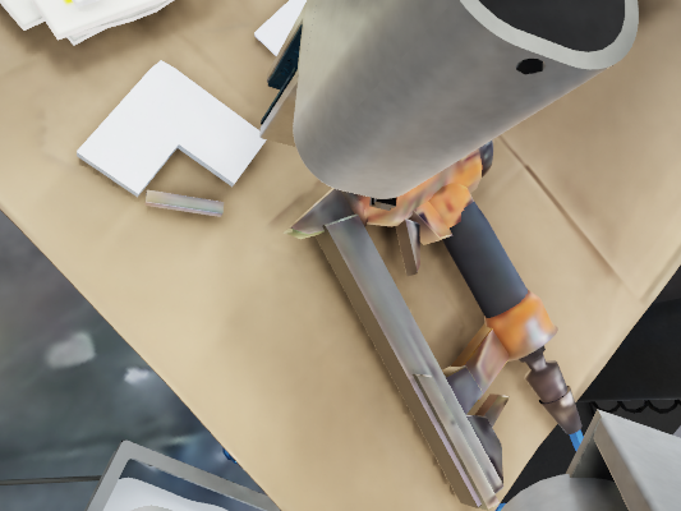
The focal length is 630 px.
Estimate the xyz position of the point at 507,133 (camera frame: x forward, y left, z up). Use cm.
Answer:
(46.9, -12.6, 9.2)

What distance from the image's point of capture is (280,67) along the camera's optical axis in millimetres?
290

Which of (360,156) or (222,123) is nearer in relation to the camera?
(360,156)

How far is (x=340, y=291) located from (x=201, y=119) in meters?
0.132

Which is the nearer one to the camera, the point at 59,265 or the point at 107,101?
the point at 59,265

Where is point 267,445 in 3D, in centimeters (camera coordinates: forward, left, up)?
(35.6, 4.1, -10.6)

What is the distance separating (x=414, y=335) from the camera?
37.4 cm

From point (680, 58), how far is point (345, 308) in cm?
41.3

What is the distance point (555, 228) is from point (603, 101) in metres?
0.129

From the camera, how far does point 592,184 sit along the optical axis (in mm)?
489

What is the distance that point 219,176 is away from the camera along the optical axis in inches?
14.72

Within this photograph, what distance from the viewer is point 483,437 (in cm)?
38.4

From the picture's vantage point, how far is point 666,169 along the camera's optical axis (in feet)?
1.717

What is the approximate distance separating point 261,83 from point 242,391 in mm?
190

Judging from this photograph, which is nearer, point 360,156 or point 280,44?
point 360,156

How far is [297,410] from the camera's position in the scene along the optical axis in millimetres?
366

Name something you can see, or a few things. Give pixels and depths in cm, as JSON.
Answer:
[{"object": "grey waste bin", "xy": [143, 457], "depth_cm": 53.5}]

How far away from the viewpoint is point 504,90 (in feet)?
0.413
